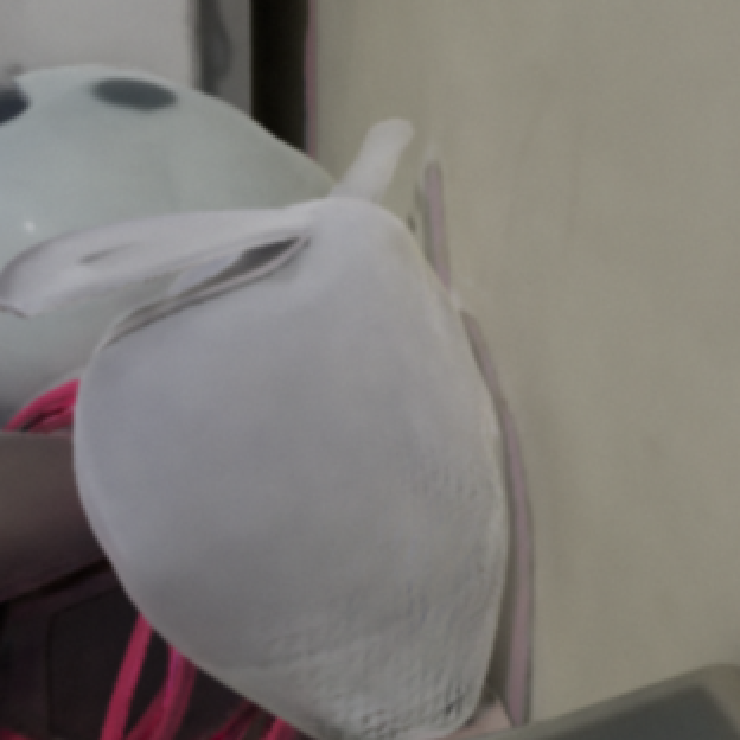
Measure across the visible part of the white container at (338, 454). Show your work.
True size ≈ 14.4 cm
Edges: (97, 539), (493, 401)
Size in the image = sqrt((493 - 97)^2 + (539 - 401)^2) = 419 px
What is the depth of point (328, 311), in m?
0.282
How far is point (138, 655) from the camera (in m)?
0.304
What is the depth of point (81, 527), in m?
0.399
